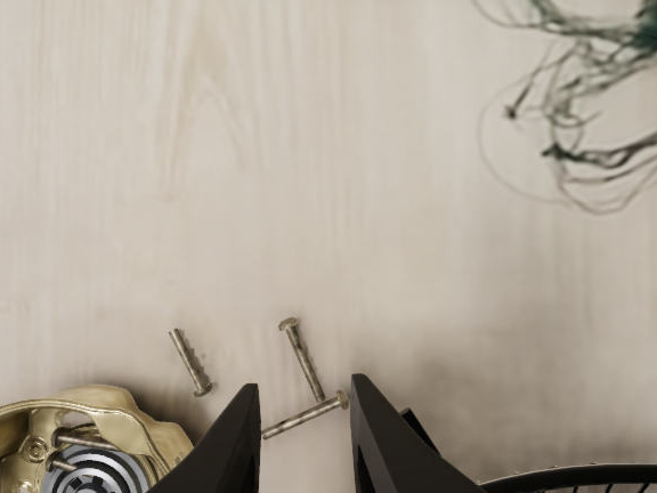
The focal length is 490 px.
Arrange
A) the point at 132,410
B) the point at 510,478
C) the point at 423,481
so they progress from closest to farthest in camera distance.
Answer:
1. the point at 423,481
2. the point at 510,478
3. the point at 132,410

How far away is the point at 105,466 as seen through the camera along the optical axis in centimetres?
17.5

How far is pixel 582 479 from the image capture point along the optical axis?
0.463 feet

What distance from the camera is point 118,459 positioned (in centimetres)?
17.6

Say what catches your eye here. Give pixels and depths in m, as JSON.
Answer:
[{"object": "metal screw", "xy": [289, 323], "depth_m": 0.174}, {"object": "black fan guard", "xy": [581, 473], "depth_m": 0.142}]

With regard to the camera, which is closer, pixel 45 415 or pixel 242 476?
pixel 242 476

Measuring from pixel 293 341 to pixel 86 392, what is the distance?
76 millimetres

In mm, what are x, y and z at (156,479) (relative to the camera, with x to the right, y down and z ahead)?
(-65, 89, 180)

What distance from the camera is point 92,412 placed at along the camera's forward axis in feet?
0.486

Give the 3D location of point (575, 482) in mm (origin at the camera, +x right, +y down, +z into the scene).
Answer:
(69, 67, 141)

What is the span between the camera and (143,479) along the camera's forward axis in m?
0.178

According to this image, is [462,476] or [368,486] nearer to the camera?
[462,476]

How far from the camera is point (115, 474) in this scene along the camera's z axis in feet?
0.575

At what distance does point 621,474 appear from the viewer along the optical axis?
14.1 cm

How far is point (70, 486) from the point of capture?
176 mm

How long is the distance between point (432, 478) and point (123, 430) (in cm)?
11.7
